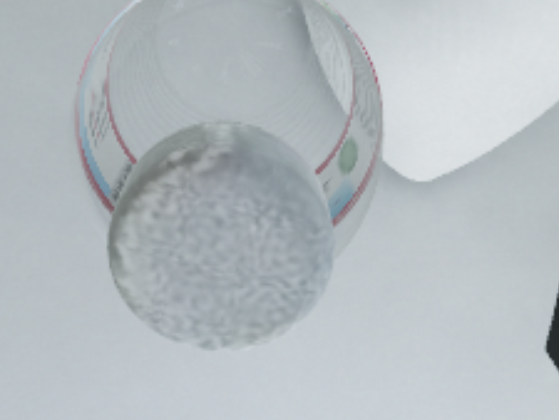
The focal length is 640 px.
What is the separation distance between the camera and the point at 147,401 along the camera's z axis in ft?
1.07

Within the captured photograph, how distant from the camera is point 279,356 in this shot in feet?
1.04

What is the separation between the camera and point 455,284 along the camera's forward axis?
30.8 centimetres

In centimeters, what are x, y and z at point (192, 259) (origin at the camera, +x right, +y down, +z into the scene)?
(-1.0, 0.6, 7.4)

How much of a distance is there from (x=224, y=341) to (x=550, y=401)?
331 millimetres

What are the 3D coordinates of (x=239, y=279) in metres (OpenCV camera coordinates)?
(-0.005, 0.008, 0.076)

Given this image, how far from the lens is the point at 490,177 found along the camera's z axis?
11.27 inches

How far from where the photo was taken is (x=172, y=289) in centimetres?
7.6

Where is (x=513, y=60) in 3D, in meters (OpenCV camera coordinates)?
(0.060, -0.037, 0.151)

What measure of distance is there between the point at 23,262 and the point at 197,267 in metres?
0.24

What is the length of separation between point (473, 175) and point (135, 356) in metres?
0.19

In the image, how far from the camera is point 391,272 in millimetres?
302

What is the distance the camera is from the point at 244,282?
7.6 cm

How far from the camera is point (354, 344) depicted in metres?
0.32

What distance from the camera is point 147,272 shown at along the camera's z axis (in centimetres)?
7.4
